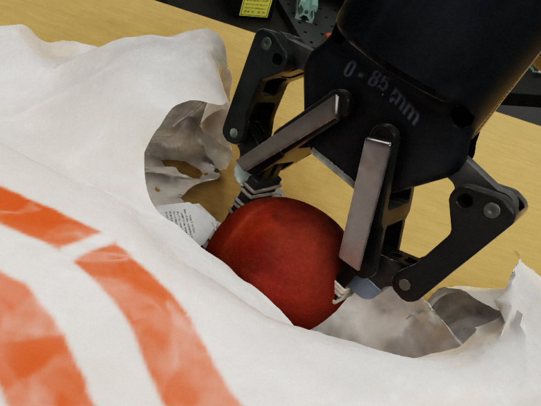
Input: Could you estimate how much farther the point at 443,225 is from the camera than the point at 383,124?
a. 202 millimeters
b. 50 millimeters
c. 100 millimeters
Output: a.
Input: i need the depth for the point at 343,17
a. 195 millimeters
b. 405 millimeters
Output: a.
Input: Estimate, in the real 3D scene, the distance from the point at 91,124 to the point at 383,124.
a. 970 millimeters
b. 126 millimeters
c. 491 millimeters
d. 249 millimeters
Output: b.
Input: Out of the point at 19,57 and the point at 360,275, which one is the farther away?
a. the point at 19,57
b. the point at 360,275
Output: a.
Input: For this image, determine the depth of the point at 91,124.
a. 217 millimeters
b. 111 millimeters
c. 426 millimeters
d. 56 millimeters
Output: a.
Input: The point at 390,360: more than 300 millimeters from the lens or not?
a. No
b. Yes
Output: a.
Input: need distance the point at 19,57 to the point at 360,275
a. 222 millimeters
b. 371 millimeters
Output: a.
